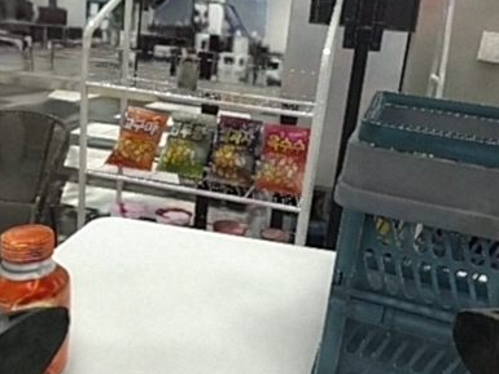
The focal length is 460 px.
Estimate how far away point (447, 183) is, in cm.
32.1
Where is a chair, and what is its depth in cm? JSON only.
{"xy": [17, 167], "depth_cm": 187.0}
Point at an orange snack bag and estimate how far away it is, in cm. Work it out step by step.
Location: (130, 143)
Opposite edges: (120, 134), (157, 147)
Size in the image = sqrt((157 - 120)^2 + (147 - 134)^2) = 39 px
True size: about 13.5 cm
Depth = focal length * true size / size in the image = 460 * 13.5 / 39 = 159.2 cm
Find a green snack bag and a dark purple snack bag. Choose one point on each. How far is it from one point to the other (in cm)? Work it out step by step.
Green snack bag: at (189, 149), depth: about 150.4 cm
Dark purple snack bag: at (231, 143), depth: about 149.4 cm
Difference across the image: about 13.6 cm
Depth difference = 150.4 - 149.4 = 1.0 cm
Distance = sqrt(difference across the image^2 + depth difference^2) = sqrt(13.6^2 + 1.0^2) = 13.6 cm
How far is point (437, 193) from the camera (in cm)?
32.4
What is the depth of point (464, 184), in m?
0.318
